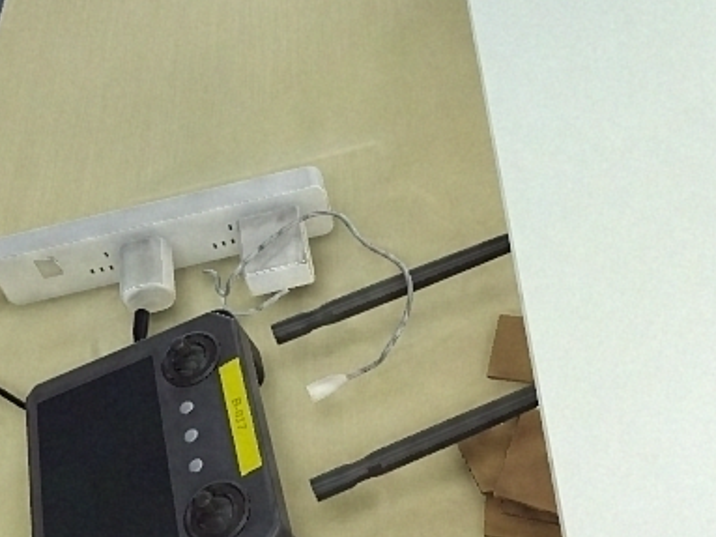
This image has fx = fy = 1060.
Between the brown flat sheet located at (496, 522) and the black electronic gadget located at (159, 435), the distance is 19.5 cm.
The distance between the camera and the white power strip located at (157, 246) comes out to 71.6 cm.
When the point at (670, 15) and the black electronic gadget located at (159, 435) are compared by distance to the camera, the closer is the point at (670, 15).
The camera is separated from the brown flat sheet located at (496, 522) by 57.6 cm.
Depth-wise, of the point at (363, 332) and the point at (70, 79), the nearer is the point at (363, 332).
